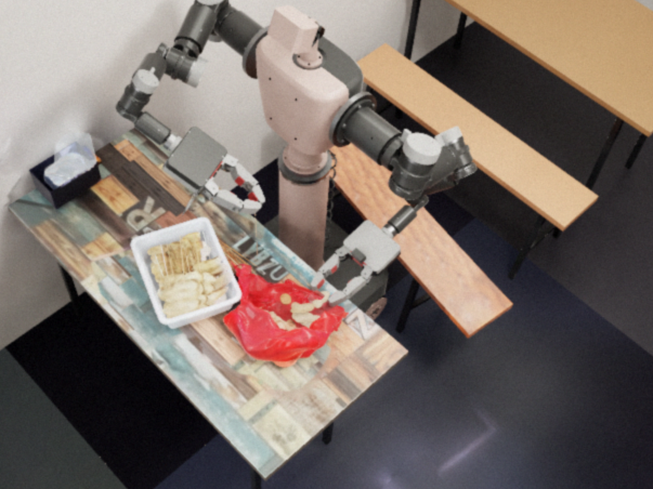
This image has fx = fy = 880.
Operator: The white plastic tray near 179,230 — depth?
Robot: 2.64 m from the camera.
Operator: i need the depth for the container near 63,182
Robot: That's 2.71 m.
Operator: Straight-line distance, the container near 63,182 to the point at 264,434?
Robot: 1.01 m
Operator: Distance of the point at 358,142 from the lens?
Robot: The camera is 2.31 m from the point at 358,142.
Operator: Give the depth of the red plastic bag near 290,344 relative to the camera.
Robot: Somewhere near 2.41 m.
